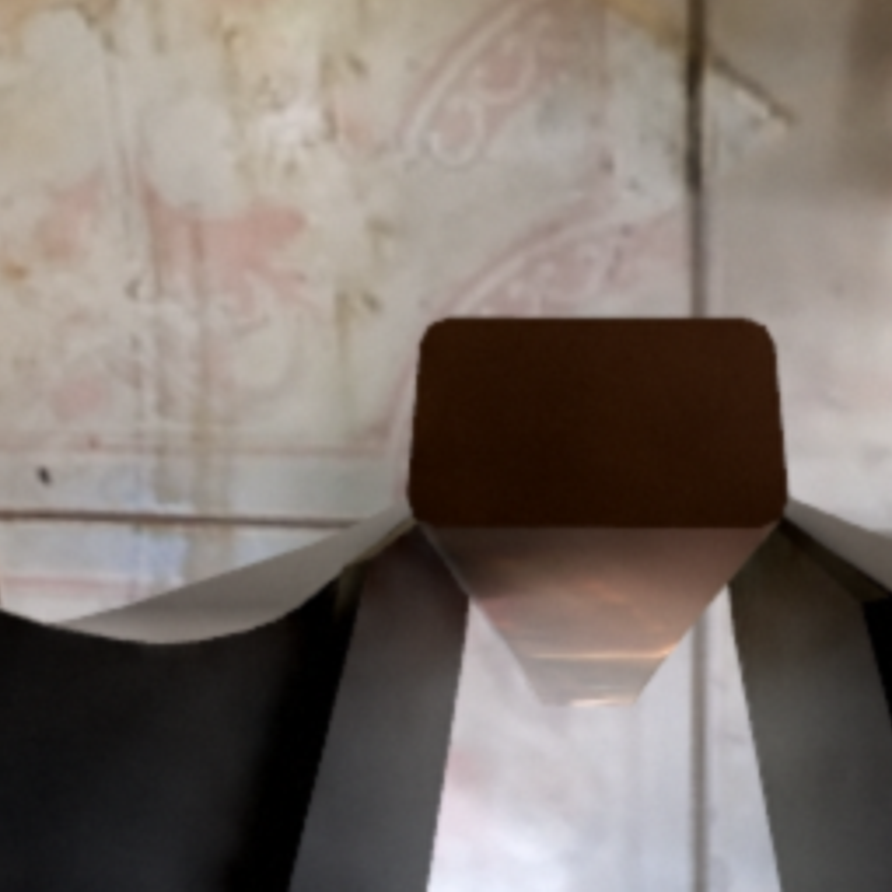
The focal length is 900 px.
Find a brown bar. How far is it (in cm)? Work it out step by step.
Location: (631, 466)
Edge pixels: (412, 512), (782, 512)
Size in pixels = 782 - 412 = 370 px
Physical size ≈ 3.5 cm
Distance = focal length * physical size / size in pixels = 900 * 3.5 / 370 = 8.5 cm
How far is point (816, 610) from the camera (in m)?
0.077
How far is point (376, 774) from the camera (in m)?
0.074
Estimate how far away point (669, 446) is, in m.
0.086
